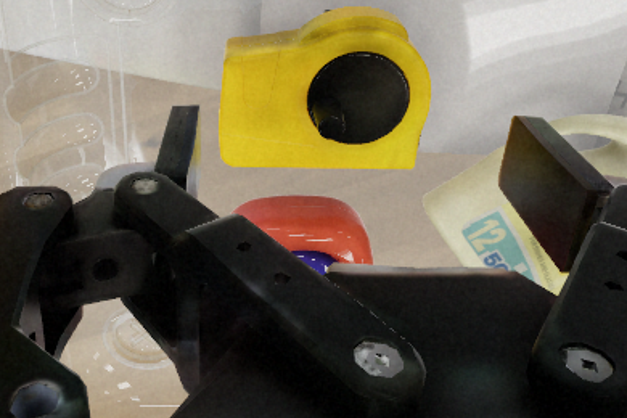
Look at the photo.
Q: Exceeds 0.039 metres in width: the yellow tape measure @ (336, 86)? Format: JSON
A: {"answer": true}
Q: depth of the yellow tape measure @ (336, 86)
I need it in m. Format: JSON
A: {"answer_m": 0.183}
